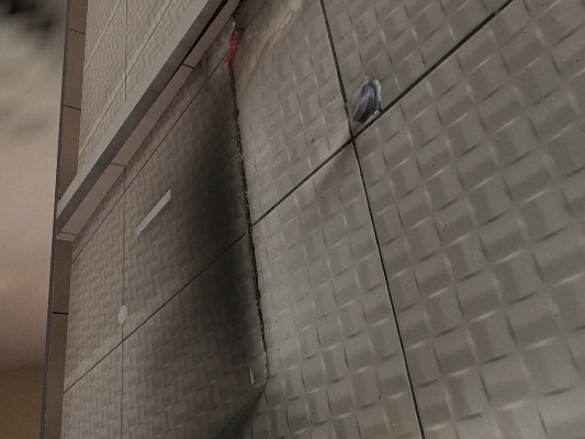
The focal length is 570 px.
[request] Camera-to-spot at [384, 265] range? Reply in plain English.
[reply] Looks like 22.3 inches.
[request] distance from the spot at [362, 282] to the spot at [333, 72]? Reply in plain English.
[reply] approx 10.8 inches
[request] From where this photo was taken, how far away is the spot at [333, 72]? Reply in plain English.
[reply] It's roughly 27.7 inches from the lens.
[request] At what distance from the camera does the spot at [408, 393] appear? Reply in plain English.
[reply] Roughly 20.1 inches.
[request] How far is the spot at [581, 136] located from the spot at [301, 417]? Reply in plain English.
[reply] The distance is about 15.8 inches.
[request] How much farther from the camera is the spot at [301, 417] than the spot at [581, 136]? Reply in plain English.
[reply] Just about 7.9 inches.
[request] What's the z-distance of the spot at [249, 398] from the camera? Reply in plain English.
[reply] That's 28.1 inches.
